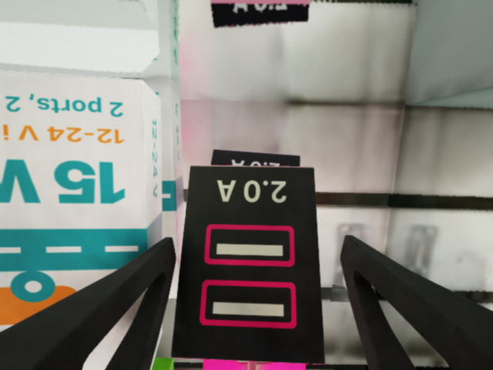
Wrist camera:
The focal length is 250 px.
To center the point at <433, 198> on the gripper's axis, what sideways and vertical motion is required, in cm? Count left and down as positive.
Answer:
[-13.3, 2.0]
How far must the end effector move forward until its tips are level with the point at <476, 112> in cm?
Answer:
7.4
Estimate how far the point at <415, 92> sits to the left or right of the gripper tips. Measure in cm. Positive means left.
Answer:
-10.6
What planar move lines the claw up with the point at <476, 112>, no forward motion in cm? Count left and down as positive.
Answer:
[-13.5, -4.3]
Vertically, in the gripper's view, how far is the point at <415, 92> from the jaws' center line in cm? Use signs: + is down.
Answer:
-5.2
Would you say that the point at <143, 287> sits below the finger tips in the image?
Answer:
yes
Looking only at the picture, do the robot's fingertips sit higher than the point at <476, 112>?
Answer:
no
